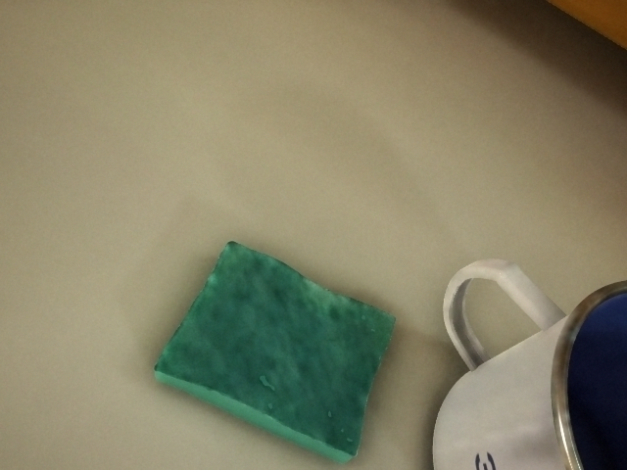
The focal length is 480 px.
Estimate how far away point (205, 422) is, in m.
0.182
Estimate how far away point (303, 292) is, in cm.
19.6
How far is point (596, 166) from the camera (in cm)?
31.3
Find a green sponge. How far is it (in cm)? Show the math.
Position in the image: (250, 305)
Opposite edges: (190, 307), (370, 390)
Apparent size = sqrt((370 - 190)^2 + (390 - 307)^2) = 198 px
Real size ≈ 7.6 cm
Distance = focal length * real size / apparent size = 480 * 7.6 / 198 = 18.4 cm
